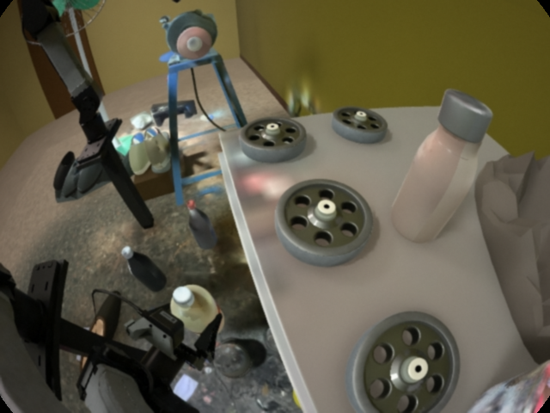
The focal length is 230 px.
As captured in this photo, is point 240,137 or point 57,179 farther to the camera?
point 57,179

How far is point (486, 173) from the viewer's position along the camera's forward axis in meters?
0.14

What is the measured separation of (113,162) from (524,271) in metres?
0.76

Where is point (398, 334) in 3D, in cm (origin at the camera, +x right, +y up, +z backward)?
(5.3, -5.5, -7.8)

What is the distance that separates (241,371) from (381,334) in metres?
0.48

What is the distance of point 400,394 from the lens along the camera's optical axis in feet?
0.20

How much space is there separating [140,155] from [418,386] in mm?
942

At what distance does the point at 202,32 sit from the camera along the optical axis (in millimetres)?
303

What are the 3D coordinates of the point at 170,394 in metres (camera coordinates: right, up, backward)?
(-0.135, -0.243, -0.205)

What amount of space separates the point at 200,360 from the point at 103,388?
164mm

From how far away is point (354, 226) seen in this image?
11.9cm

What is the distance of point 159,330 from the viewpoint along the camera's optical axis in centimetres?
22.9

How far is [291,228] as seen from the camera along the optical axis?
11.8cm

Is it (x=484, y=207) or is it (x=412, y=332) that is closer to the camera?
(x=412, y=332)

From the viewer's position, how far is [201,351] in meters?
0.28

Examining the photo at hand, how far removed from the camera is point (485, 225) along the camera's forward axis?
0.391 ft

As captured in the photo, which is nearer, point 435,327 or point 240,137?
point 435,327

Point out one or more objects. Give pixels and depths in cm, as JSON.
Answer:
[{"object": "bench grinder", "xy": [174, 31], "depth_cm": 44.8}, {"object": "dark grey container", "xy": [227, 361], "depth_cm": 40.4}, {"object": "capped container", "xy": [428, 203], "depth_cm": 9.8}, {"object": "grey wheel", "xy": [303, 243], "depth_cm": 10.9}]
